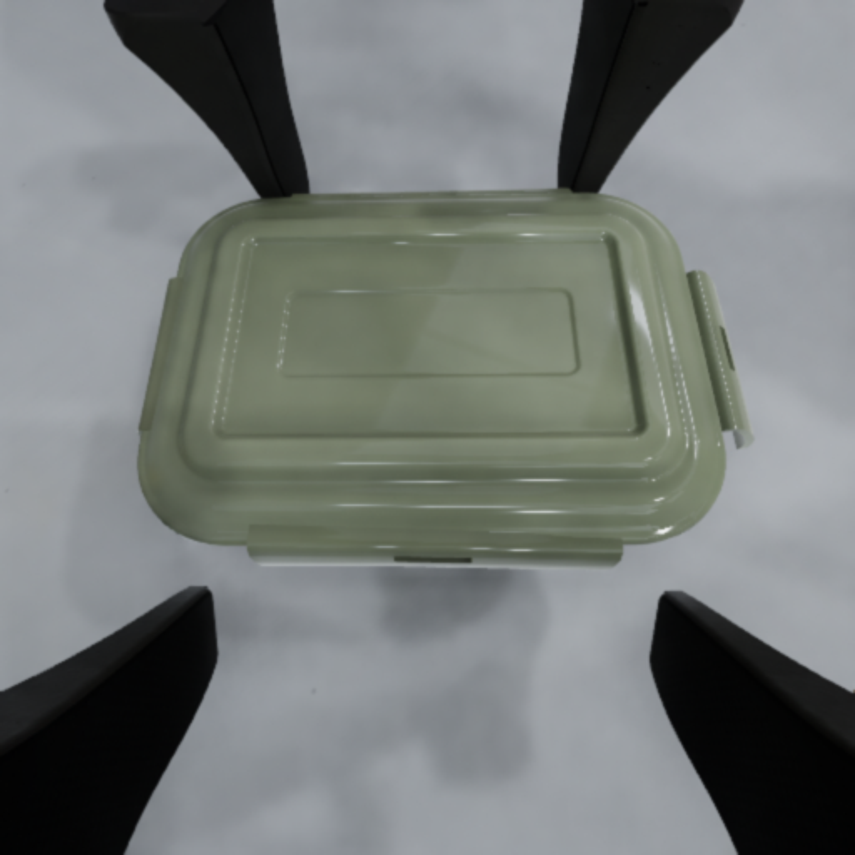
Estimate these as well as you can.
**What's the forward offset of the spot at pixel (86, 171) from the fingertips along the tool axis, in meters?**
0.144 m.

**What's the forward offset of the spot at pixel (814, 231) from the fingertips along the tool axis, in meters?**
0.121 m.

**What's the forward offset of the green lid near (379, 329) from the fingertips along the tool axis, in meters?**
0.024 m.

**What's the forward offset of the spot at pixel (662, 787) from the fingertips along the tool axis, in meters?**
0.007 m.

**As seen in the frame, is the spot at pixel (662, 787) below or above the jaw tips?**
Below.

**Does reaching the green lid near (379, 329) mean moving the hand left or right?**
Left.

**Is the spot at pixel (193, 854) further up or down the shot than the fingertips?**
Down.

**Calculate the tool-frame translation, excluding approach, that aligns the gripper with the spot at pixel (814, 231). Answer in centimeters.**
Right: 15.5 cm and up: 10.2 cm.

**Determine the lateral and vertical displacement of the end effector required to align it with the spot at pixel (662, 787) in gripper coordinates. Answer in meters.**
Right: 0.062 m and down: 0.056 m.

